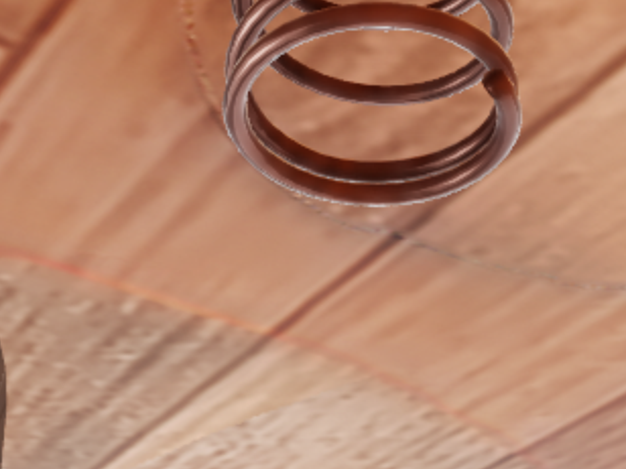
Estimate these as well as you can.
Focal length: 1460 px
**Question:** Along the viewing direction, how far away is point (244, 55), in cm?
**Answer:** 10.2 cm

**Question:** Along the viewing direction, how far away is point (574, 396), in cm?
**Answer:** 20.7 cm

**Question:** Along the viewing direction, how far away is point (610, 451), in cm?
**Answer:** 22.2 cm

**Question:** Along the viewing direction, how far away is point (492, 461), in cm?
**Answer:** 22.6 cm

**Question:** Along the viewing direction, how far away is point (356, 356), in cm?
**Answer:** 19.8 cm

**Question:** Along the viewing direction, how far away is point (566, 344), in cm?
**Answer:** 19.4 cm

